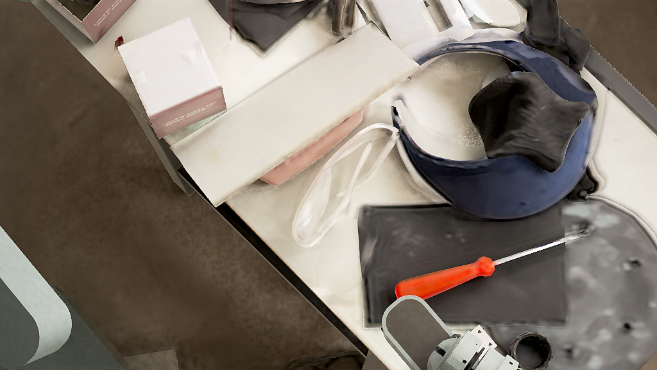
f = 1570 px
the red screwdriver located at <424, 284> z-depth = 169 cm
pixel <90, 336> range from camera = 214 cm
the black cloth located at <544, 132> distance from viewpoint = 168 cm
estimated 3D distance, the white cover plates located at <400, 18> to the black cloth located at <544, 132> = 22 cm
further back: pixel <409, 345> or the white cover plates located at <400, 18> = The white cover plates located at <400, 18>
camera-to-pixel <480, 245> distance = 173 cm
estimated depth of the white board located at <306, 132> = 167 cm
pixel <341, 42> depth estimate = 176 cm
